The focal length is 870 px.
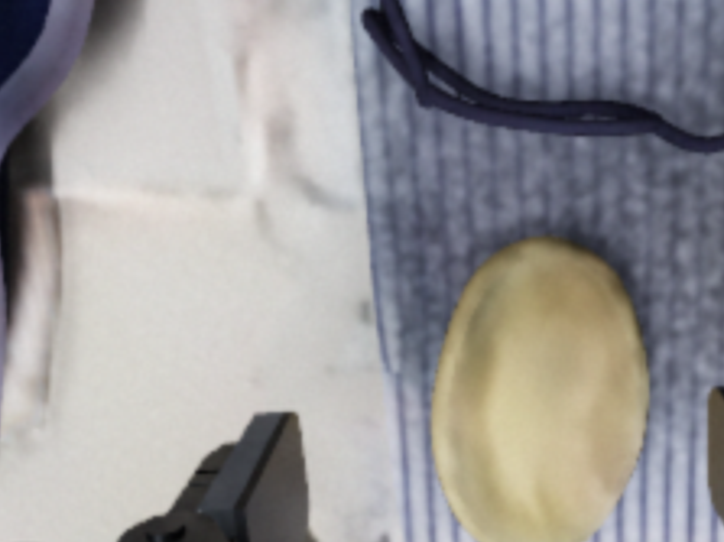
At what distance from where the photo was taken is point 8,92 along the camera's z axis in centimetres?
17.7

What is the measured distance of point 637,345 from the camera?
0.18 metres

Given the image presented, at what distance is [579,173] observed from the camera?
18.1 centimetres

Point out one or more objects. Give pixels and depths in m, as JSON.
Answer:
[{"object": "yellowish-brown oval block", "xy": [569, 413], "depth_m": 0.186}]

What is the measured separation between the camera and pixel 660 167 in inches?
7.04

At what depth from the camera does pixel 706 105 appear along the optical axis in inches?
6.89

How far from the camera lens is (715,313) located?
18.4 centimetres

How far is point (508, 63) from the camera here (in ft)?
0.58

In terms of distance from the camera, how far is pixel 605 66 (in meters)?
0.18
